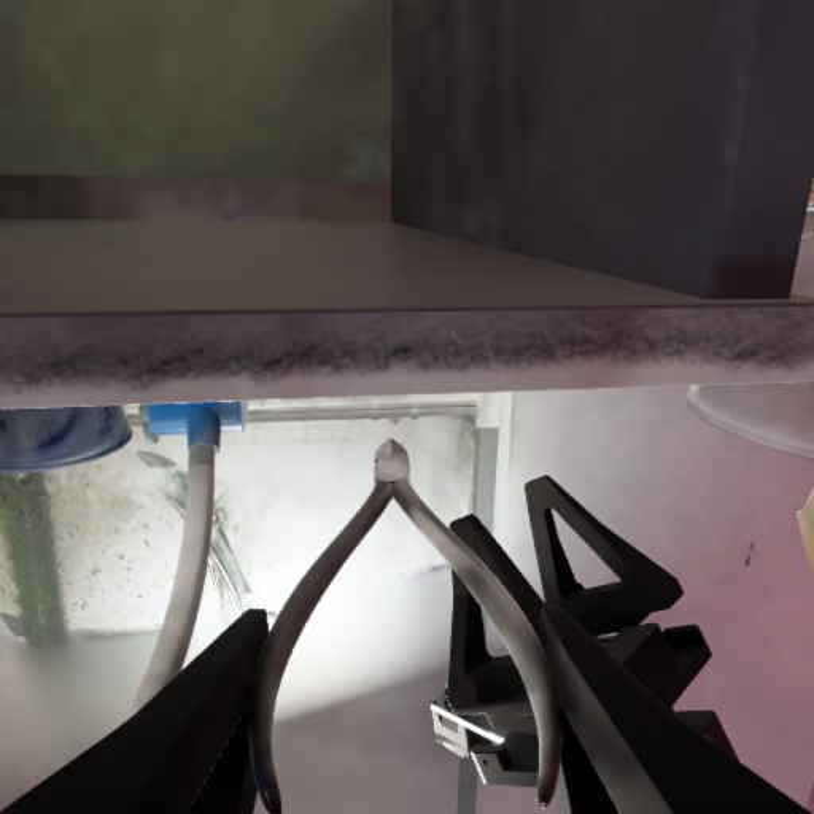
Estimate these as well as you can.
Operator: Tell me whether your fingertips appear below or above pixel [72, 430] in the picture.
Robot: Below.
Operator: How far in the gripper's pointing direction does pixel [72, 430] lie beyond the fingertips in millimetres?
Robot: 208 mm.
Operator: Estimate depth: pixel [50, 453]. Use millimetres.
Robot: 319 mm.
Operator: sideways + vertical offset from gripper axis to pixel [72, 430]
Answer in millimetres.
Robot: Left by 167 mm, down by 70 mm.
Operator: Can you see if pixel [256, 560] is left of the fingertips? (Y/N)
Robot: Y.
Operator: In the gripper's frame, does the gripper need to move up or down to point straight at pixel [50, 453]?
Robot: Down.
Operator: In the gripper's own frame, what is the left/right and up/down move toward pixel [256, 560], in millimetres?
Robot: Left by 107 mm, down by 219 mm.
